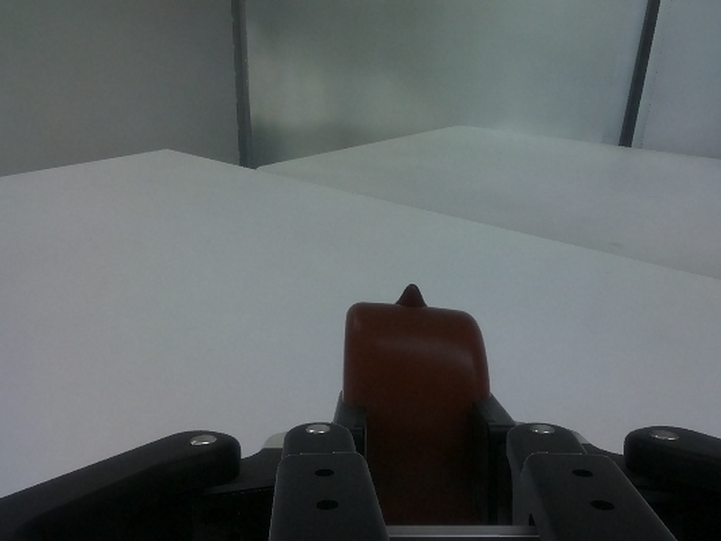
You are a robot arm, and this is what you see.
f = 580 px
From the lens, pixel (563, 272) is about 50.1 cm away.
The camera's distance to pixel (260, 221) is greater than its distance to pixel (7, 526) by 55.6 cm.
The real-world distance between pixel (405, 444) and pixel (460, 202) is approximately 60.2 cm.
